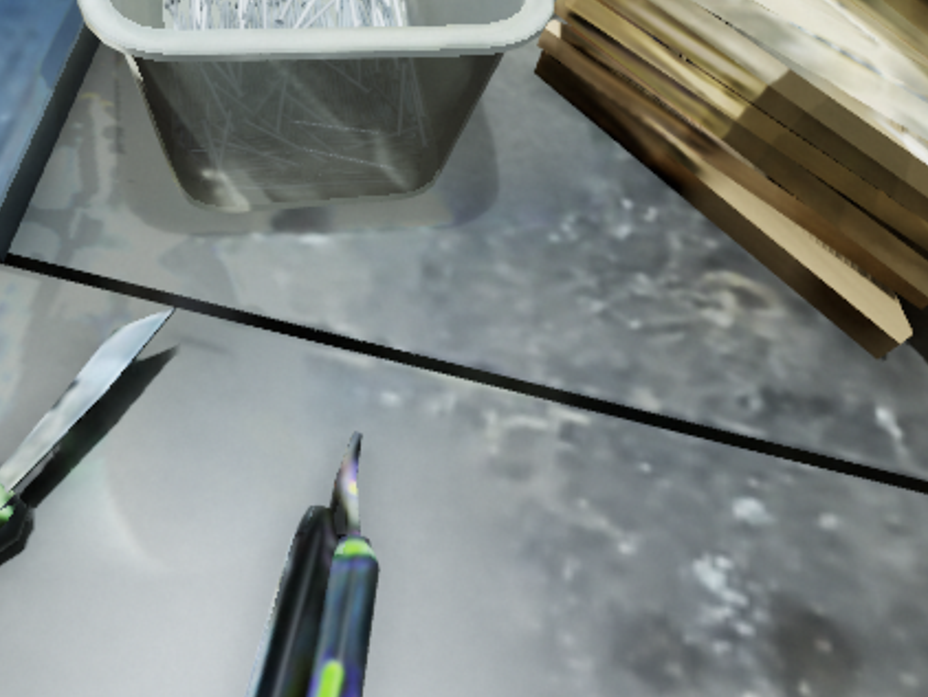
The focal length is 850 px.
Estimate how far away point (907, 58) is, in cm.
23.0
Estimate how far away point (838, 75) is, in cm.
24.3
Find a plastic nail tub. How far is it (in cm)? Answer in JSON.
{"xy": [289, 93], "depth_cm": 23.2}
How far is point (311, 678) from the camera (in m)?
0.203
